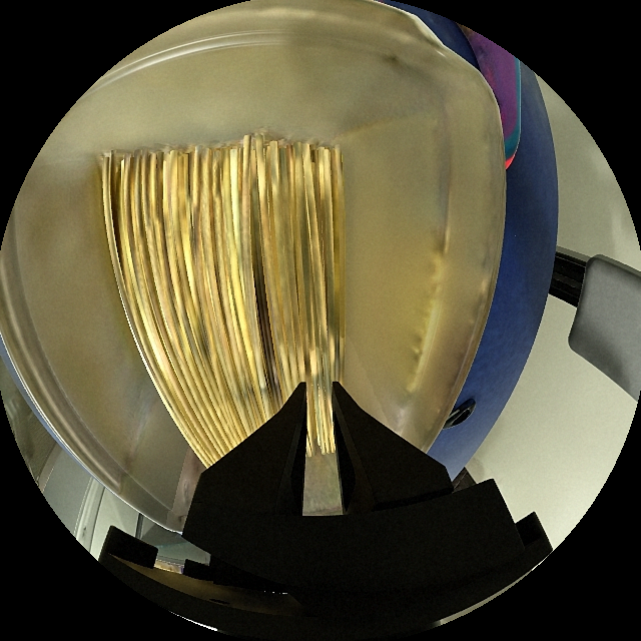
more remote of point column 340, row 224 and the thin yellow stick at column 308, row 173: Point column 340, row 224
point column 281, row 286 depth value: 115 millimetres
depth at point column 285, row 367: 138 millimetres
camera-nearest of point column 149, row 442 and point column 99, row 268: Point column 99, row 268
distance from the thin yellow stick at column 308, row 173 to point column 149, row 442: 201 millimetres
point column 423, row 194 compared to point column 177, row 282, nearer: Point column 423, row 194
